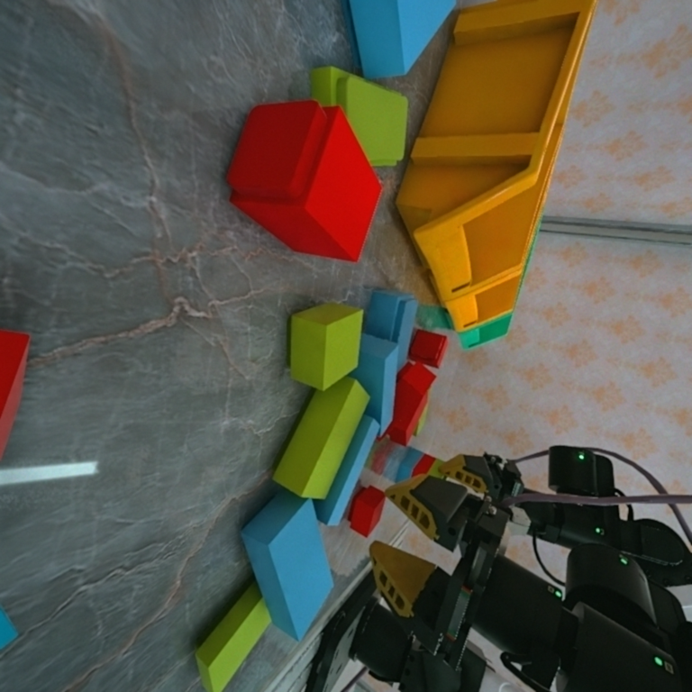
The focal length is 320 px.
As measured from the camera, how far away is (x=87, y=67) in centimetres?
6.7

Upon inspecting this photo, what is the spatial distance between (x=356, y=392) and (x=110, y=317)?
0.12 metres

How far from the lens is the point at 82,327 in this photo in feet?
0.26

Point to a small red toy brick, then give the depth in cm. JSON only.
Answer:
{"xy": [365, 501], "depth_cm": 29.7}

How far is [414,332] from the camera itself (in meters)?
0.33

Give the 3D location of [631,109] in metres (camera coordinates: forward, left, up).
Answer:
(0.453, -0.406, 0.336)

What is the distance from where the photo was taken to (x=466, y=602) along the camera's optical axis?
0.741ft

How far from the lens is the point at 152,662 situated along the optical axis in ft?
0.43

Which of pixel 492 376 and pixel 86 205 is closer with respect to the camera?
pixel 86 205

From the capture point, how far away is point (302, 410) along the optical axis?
0.18 meters

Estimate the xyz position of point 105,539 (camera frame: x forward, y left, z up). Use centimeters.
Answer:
(9.9, 7.4, -6.0)

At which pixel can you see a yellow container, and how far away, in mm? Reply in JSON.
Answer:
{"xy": [503, 111], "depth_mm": 188}

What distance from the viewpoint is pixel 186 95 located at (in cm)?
8.4

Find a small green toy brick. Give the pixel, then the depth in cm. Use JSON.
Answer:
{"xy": [325, 358], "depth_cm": 13.7}

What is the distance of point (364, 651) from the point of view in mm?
380

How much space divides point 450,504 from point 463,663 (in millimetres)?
249

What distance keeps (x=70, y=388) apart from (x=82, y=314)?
1.9cm

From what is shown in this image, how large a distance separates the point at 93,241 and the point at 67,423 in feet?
0.15

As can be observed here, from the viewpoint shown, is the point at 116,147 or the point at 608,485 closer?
the point at 116,147

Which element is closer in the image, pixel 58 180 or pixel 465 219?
pixel 58 180
